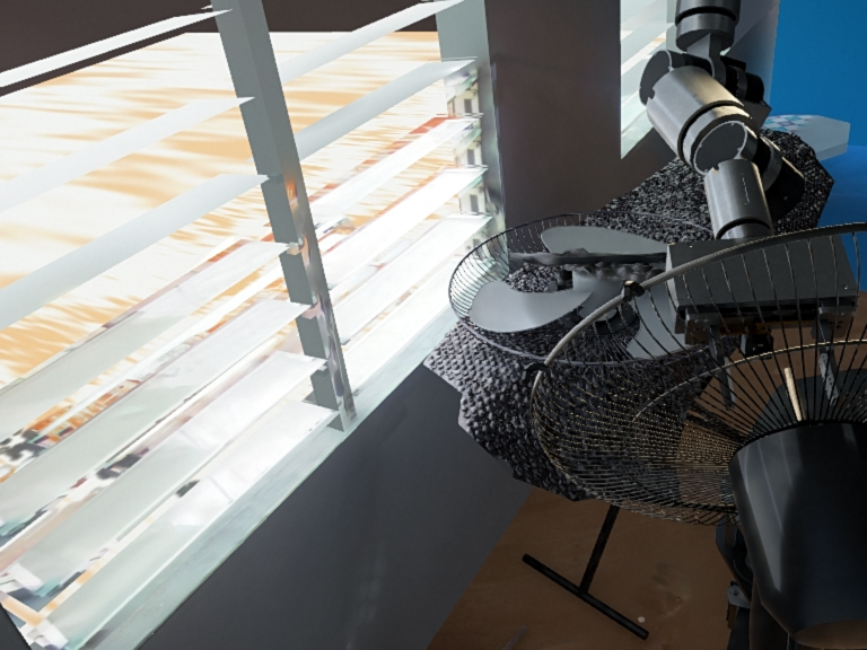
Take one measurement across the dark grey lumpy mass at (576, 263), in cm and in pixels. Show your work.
Physical span ≈ 20.9 cm
Edges: (513, 260), (659, 268)
Span in pixels = √((659 − 513)² + (268 − 260)²) = 146 px
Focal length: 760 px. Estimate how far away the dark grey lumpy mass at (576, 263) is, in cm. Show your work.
Distance = focal length × physical span / span in pixels = 760 × 20.9 / 146 = 108.8 cm
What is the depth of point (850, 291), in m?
0.637
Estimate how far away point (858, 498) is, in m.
0.504
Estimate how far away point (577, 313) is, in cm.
111.6
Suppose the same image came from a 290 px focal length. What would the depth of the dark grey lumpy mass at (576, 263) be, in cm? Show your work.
Distance = focal length × physical span / span in pixels = 290 × 20.9 / 146 = 41.5 cm
